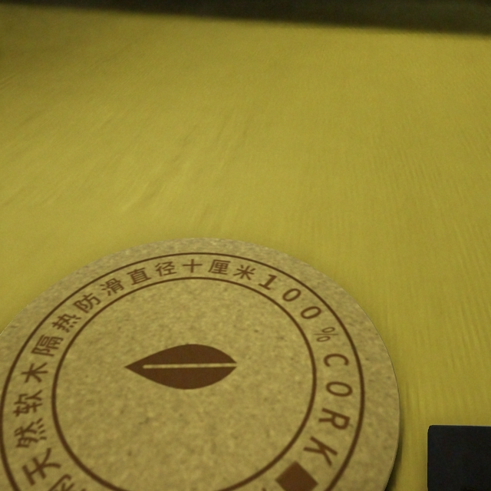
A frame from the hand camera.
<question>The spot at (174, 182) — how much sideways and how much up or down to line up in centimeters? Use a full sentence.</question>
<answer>For the TCP to aim directly at the spot at (174, 182), the required in-plane correction is 1.7 centimetres to the left and 6.8 centimetres up.</answer>
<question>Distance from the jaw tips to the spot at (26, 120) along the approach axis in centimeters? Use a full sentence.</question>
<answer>Projected onto the approach axis, the distance from the fingertips to the spot at (26, 120) comes to 13.7 centimetres.</answer>
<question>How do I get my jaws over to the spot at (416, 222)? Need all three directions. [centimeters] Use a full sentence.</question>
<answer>To touch the spot at (416, 222), the robot must shift its gripper 7.3 centimetres to the right, 5.1 centimetres up and 7.2 centimetres forward.</answer>
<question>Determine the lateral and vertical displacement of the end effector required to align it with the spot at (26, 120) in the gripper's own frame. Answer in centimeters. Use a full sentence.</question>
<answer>In gripper coordinates, pointing the fingers straight at the spot at (26, 120) calls for a shift of 9.7 centimetres to the left and 10.4 centimetres up.</answer>
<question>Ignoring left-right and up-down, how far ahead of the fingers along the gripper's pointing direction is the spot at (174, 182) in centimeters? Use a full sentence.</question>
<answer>The fingertips would draw level with the spot at (174, 182) after a forward move of 9.2 centimetres.</answer>
